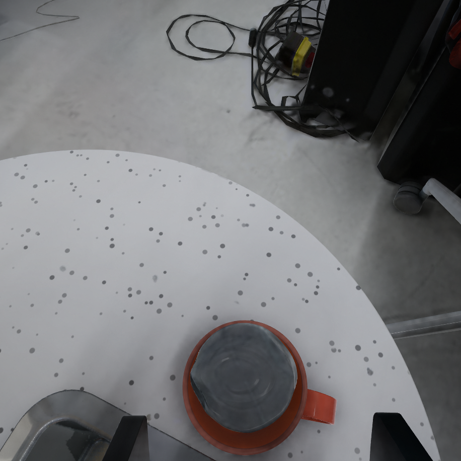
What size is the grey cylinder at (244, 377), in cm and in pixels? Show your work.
Physical size ≈ 4.2 cm
Endpoints: (206, 339), (281, 414)
Size in the image = √((281 - 206)² + (414 - 339)²) = 106 px
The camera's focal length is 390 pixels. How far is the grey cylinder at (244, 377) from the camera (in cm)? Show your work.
Distance from the camera = focal length · physical size / size in the image = 390 · 4.2 / 106 = 15.5 cm
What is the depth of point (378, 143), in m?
1.02
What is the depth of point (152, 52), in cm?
117.1
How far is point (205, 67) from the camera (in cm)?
114.4
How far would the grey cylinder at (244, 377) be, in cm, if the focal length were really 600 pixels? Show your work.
Distance from the camera = focal length · physical size / size in the image = 600 · 4.2 / 106 = 23.8 cm
